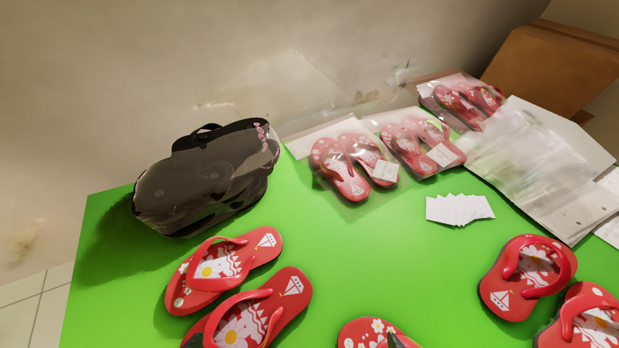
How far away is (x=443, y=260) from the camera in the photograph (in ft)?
1.156

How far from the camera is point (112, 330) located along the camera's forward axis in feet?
0.913

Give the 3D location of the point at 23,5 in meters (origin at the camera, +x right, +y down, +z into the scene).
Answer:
(-0.586, -0.347, 0.454)

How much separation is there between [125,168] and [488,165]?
110.3cm

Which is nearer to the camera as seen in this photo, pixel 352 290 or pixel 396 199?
pixel 352 290

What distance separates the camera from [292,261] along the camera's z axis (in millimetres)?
340

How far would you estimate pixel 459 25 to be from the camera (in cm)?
103.9

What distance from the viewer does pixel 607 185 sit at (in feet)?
1.523

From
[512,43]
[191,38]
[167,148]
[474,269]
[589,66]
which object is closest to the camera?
[474,269]

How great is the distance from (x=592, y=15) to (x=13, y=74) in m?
2.264

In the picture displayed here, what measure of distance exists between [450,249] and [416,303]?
114mm

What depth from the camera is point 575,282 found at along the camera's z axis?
0.340m

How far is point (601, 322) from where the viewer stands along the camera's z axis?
0.968 feet

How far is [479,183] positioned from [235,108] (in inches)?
30.68

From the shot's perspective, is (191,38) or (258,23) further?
(258,23)

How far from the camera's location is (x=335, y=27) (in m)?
0.781

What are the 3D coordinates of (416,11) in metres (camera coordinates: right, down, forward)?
(0.428, -0.649, 0.882)
